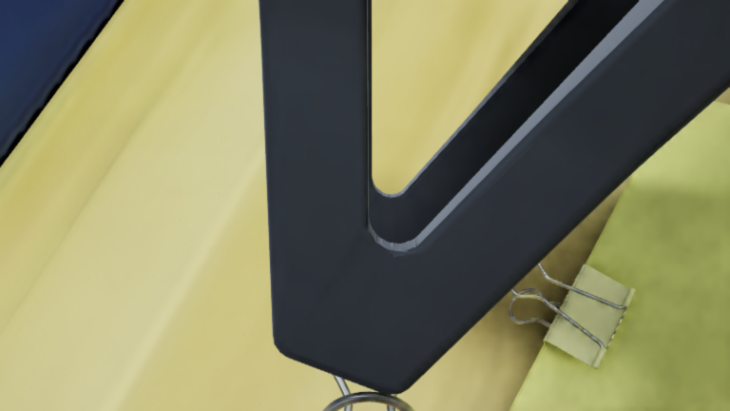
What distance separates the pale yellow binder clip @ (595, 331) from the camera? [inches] ~9.3 in.
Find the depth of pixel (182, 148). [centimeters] ~35.2 cm.
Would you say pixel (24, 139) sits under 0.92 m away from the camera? Yes.
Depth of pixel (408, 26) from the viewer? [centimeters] ~34.8 cm.
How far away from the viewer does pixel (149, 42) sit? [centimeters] ~40.1 cm.
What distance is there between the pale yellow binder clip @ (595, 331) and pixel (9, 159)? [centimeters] ~27.5 cm.
